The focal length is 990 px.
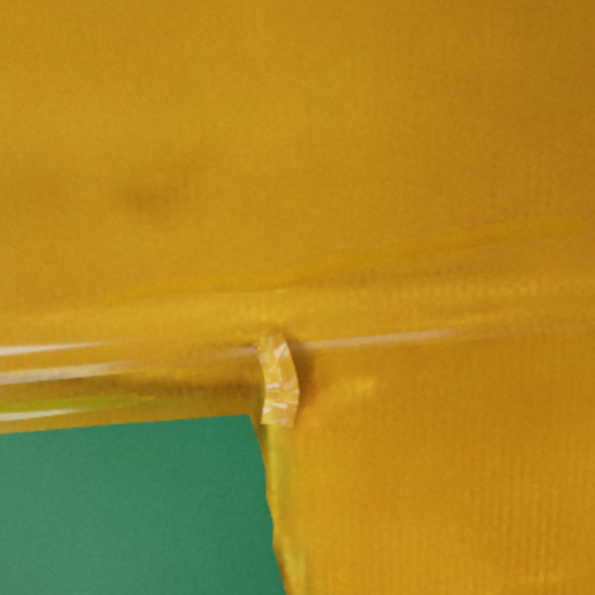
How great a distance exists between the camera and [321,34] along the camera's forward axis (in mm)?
216

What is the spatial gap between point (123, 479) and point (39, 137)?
0.089 m

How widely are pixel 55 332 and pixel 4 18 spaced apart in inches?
2.83

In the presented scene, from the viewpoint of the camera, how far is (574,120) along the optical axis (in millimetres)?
223

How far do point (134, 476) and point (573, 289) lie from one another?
0.386 ft

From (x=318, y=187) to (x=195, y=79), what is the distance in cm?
3.6

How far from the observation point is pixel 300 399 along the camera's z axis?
0.804 feet

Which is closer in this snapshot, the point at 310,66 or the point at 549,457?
the point at 310,66

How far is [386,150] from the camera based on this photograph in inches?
8.81

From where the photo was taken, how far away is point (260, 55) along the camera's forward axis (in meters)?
0.217

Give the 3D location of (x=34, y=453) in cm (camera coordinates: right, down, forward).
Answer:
(-6.8, 4.0, 24.9)

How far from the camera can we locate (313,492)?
0.253 metres

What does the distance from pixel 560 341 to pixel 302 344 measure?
62 millimetres

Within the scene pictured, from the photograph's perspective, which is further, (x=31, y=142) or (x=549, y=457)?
(x=549, y=457)

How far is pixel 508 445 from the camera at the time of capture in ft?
0.819

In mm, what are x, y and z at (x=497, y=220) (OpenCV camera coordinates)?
(45, -17, 229)

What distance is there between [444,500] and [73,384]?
9.9cm

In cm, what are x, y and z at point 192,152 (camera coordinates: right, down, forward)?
(-2.4, -3.2, 22.3)

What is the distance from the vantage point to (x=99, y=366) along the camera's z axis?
0.240 metres

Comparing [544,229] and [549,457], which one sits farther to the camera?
[549,457]

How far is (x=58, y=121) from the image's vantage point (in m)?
0.220
